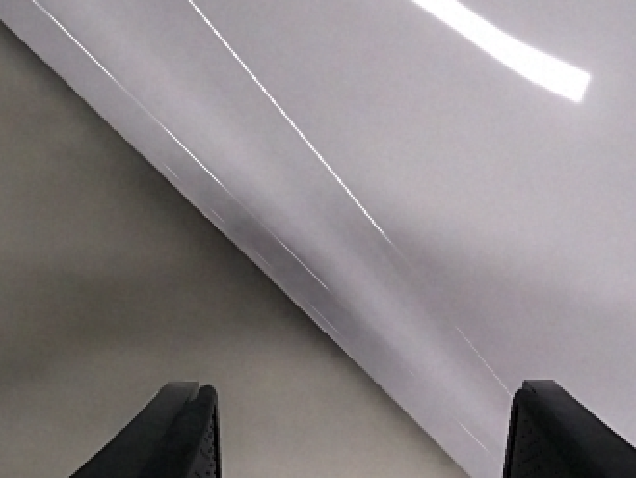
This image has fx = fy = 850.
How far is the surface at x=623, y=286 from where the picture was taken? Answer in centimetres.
17.3

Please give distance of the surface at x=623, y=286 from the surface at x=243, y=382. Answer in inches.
3.2

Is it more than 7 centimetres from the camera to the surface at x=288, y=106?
Yes

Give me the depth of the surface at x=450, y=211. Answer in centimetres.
15.5

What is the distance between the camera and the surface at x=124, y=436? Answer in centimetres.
9.9

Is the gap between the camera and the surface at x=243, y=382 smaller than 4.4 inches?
No

